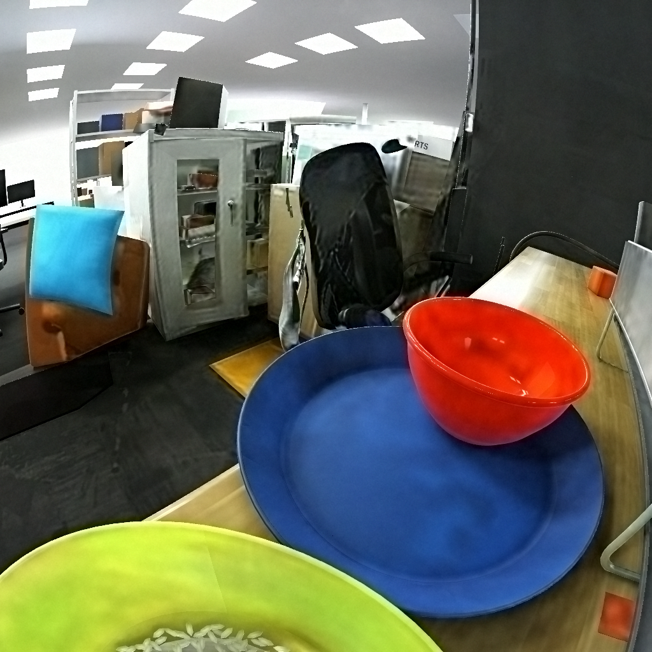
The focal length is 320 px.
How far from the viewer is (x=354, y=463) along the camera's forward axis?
0.468 feet

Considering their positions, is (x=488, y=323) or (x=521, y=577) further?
(x=488, y=323)

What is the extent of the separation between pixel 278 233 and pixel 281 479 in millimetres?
1622

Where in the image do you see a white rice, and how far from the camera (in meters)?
(195,646), 0.059 meters

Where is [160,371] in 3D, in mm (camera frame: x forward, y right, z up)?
(1382, -791, -217)

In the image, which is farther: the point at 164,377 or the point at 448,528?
the point at 164,377

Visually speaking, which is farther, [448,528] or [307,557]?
[448,528]

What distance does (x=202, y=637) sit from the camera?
6.4 centimetres

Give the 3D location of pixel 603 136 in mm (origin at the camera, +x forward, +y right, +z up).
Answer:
(560, 802, 546)

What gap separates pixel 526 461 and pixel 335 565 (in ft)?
0.388

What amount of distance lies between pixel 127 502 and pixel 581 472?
110.3 cm

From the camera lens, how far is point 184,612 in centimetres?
6.9

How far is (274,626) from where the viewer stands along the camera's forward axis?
0.231 ft

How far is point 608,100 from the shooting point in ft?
1.638

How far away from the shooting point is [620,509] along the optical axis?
10.1 centimetres

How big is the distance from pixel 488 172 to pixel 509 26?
0.547m

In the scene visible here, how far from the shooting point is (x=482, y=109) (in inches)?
30.75

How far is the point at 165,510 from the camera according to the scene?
0.110 meters

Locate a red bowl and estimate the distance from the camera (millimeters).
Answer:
(468, 351), 201 millimeters
